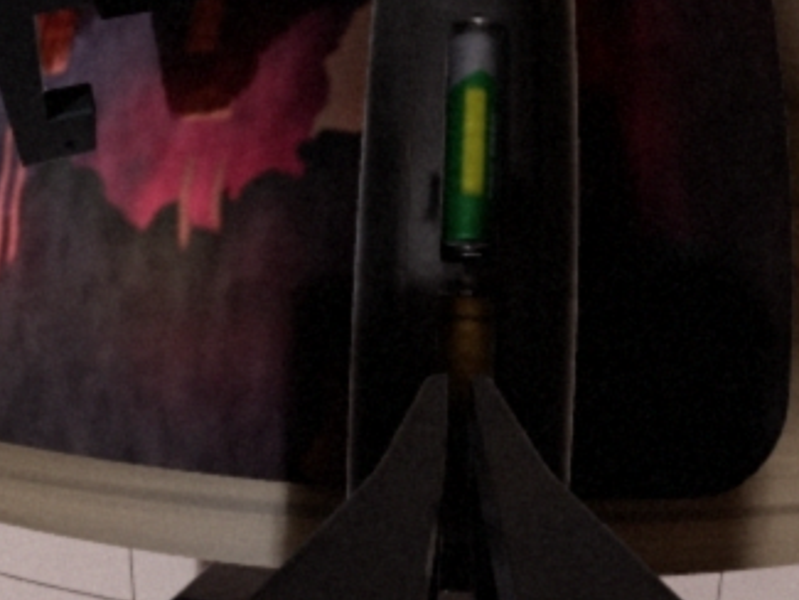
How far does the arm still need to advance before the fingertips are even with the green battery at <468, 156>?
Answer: 1.3 in
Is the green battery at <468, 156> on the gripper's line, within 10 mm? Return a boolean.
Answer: false
